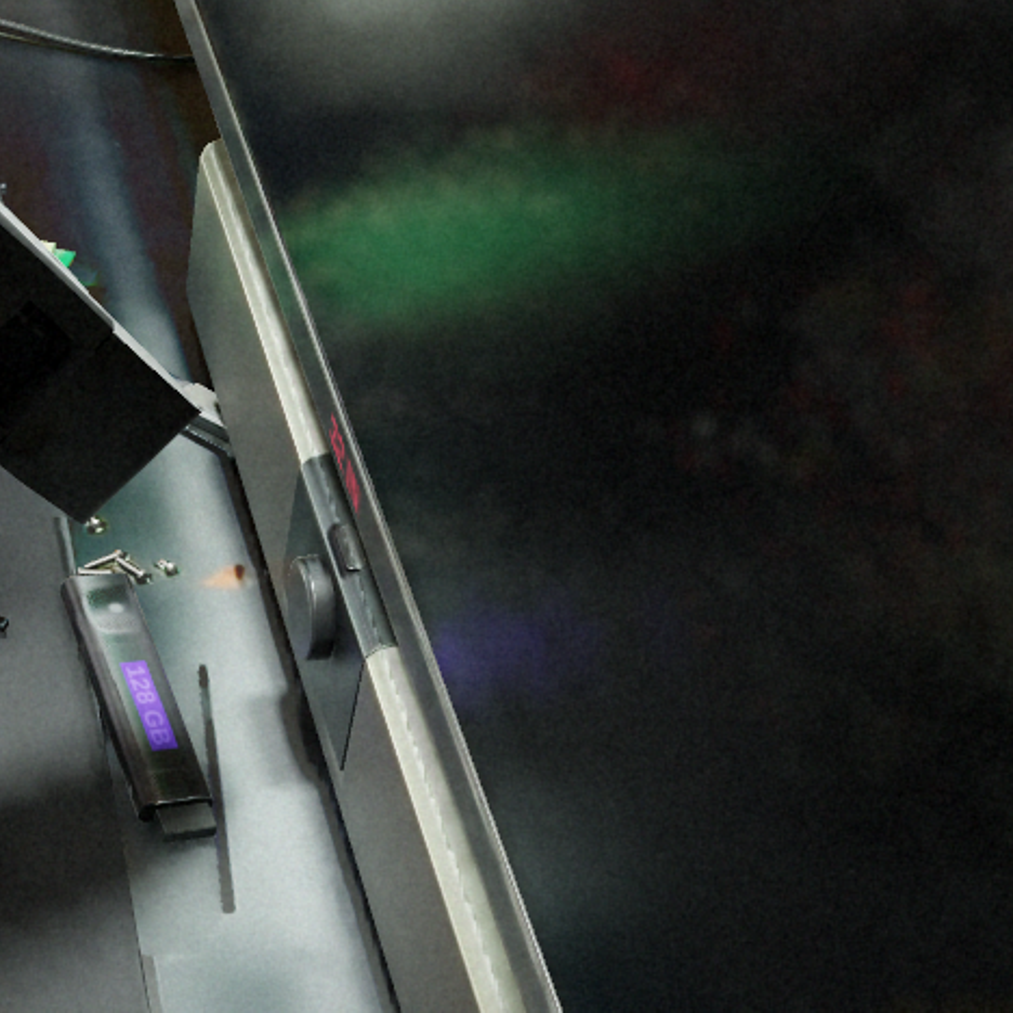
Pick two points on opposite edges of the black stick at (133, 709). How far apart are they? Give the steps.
Real size ≈ 2.1 cm
Edges: (104, 721), (174, 694)
Size in pixels = sqrt((174 - 104)^2 + (721 - 694)^2) = 75 px
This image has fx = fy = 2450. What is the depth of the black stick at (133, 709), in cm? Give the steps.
Distance from the camera = focal length * real size / size in pixels = 2450 * 2.1 / 75 = 68.6 cm
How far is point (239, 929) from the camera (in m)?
0.617
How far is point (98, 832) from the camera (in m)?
0.635
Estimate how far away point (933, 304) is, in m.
0.291
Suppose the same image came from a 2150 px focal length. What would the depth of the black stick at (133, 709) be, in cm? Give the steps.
Distance from the camera = focal length * real size / size in pixels = 2150 * 2.1 / 75 = 60.2 cm
